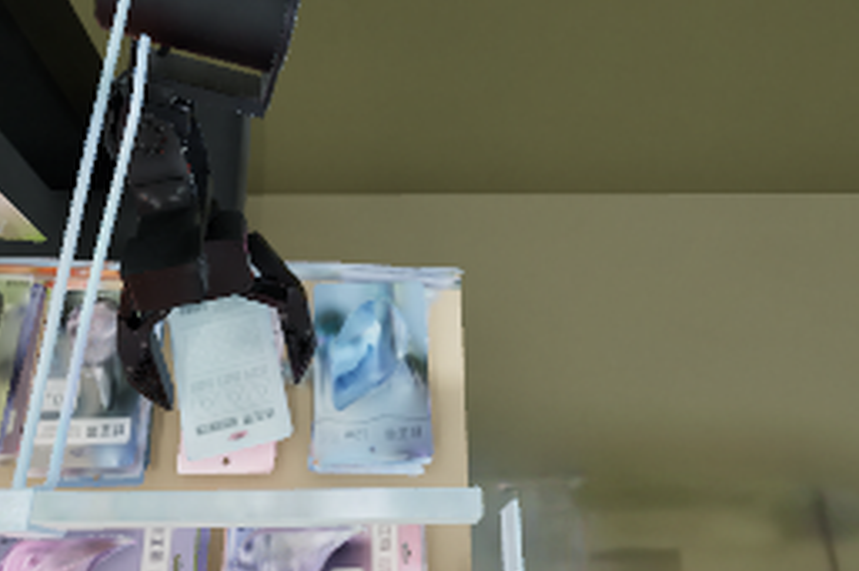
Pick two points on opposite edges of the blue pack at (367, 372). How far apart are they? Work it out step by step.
Real size ~ 9.8 cm
Edge pixels: (314, 375), (427, 370)
Size in the image = sqrt((427 - 314)**2 + (375 - 370)**2) = 113 px
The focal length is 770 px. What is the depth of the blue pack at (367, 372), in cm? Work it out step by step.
Distance = focal length * real size / size in the image = 770 * 9.8 / 113 = 66.8 cm
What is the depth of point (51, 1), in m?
1.215
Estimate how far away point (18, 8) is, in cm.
110.6
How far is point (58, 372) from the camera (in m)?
0.641
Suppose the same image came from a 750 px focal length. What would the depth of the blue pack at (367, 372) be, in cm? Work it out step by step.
Distance = focal length * real size / size in the image = 750 * 9.8 / 113 = 65.0 cm
